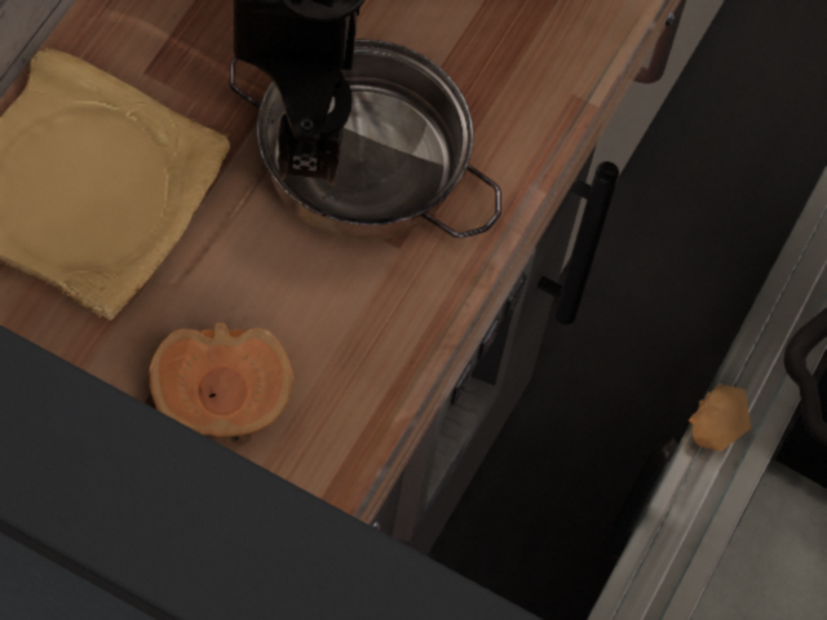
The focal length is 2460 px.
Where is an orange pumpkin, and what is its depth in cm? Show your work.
Position in the image: (204, 380)
Endpoints: (149, 368), (291, 391)
Size in the image = sqrt((291 - 149)**2 + (391 - 368)**2) = 144 px
Real size ~ 6.2 cm
Depth = focal length * real size / size in the image = 2460 * 6.2 / 144 = 105.9 cm
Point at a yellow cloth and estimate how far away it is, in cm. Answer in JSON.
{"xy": [106, 162], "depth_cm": 114.0}
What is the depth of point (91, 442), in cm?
83.8
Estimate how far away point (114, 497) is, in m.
0.829
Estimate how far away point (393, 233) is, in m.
1.132
